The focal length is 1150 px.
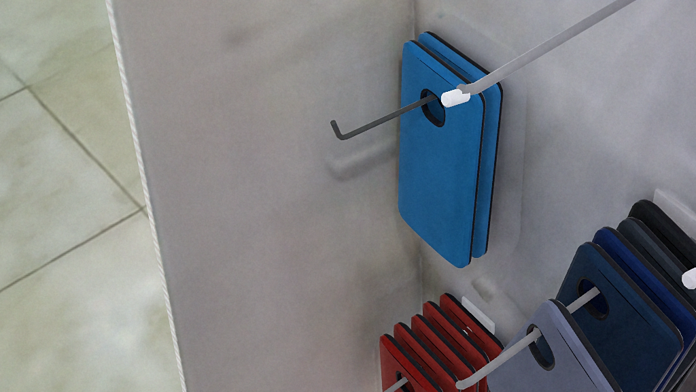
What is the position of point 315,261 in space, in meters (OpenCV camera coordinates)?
(-0.024, 0.048, 0.836)

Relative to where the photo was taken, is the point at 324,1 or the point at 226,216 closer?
the point at 324,1

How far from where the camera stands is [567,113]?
66.4cm

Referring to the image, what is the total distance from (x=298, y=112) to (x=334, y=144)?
0.05 metres

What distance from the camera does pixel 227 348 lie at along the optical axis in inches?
32.72

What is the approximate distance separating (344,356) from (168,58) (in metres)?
0.37

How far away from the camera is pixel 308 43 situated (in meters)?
0.70

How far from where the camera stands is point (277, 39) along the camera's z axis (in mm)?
685

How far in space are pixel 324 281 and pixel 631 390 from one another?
11.40 inches

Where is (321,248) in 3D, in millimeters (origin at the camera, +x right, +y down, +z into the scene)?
(-19, 38, 831)

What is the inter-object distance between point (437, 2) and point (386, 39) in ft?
0.15

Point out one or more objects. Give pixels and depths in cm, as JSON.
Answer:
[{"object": "hanging blue cases", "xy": [453, 163], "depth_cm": 73.4}]

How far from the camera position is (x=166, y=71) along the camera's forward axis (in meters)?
0.65

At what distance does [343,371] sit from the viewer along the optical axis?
0.95 m

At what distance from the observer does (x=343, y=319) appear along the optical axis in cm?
90.2

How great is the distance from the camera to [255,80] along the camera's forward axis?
2.274 ft

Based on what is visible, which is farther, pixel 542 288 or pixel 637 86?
pixel 542 288

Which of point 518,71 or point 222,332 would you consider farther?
point 222,332
